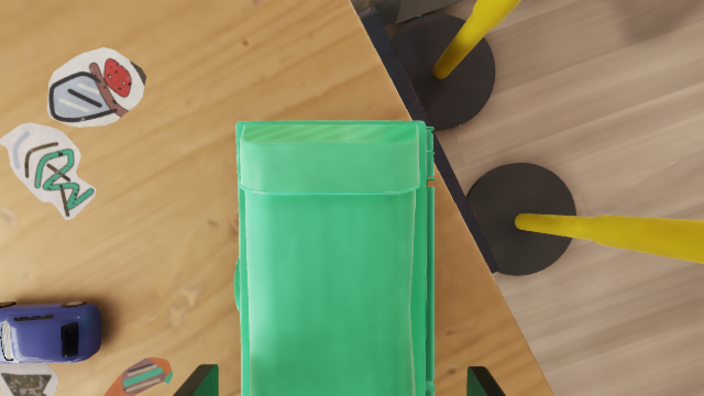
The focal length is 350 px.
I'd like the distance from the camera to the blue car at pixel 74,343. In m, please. Around 0.195 m.
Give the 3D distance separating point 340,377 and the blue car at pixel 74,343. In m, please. Around 0.172 m.
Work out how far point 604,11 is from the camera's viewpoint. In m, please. Around 1.092 m.
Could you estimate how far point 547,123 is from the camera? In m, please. Around 1.111 m.
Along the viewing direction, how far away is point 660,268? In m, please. Around 1.140 m.
